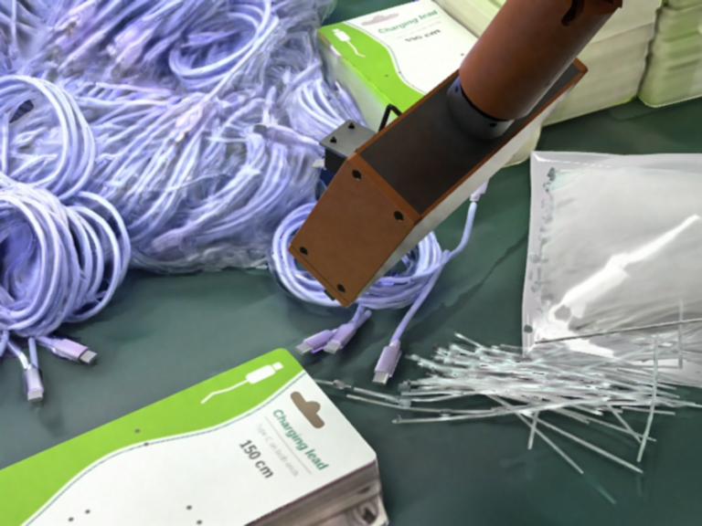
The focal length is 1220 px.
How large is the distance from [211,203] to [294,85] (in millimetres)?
147

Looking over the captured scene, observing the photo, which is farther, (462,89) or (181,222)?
(181,222)

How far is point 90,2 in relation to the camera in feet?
2.75

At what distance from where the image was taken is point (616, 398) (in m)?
0.68

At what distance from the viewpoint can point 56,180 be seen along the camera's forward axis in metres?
0.76

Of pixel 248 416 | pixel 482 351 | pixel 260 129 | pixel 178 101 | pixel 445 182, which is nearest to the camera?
pixel 445 182

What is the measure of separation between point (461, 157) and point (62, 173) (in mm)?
299

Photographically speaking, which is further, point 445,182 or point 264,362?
point 264,362

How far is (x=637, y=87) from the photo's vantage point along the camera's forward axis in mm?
920

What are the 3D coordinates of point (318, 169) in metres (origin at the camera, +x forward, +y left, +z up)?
(0.825, 0.022, 0.063)

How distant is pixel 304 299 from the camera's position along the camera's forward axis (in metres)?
0.74

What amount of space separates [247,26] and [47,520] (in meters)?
0.40

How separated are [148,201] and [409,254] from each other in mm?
169

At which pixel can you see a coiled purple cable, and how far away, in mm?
(426, 253), 755 mm

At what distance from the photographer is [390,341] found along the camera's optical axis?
0.71m

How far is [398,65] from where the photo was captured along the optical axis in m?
0.89

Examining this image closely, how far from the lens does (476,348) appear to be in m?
0.71

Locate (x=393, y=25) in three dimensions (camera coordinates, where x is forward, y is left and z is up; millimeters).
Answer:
(943, -33, 184)
